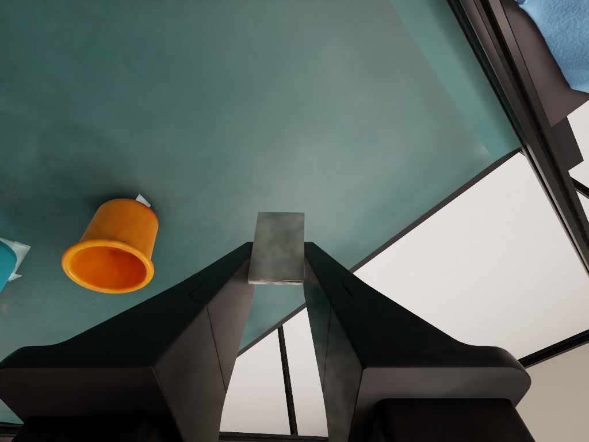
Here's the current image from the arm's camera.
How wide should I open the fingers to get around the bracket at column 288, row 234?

1.9 centimeters

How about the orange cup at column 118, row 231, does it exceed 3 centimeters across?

yes

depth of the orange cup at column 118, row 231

21.6 centimeters

